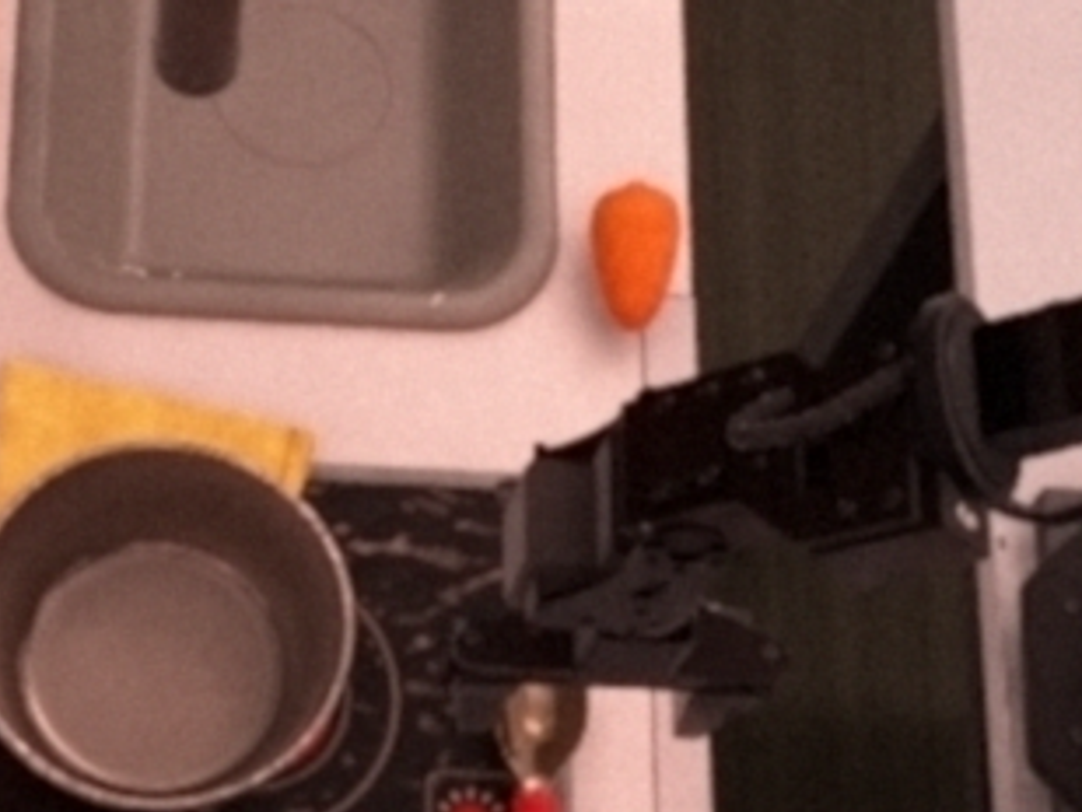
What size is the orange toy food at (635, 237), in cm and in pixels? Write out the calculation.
True span ~ 5.2 cm
Edge pixels: (635, 179), (635, 332)
Span in pixels = 332 - 179 = 153 px
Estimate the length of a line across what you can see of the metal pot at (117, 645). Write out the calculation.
True span ~ 11.7 cm
Edge pixels: (74, 790), (240, 458)
Span in pixels = sqrt((240 - 74)**2 + (790 - 458)**2) = 371 px
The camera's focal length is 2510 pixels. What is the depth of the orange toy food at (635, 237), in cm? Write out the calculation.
Distance = focal length * true span / span in pixels = 2510 * 5.2 / 153 = 85.3 cm
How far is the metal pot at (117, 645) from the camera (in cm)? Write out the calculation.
Distance = focal length * true span / span in pixels = 2510 * 11.7 / 371 = 79.2 cm
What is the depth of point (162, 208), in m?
0.92
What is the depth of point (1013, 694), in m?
0.84
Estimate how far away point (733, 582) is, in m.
1.41
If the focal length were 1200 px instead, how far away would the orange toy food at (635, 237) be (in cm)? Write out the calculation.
Distance = focal length * true span / span in pixels = 1200 * 5.2 / 153 = 40.8 cm
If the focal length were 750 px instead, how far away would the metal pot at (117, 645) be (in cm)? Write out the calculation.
Distance = focal length * true span / span in pixels = 750 * 11.7 / 371 = 23.7 cm
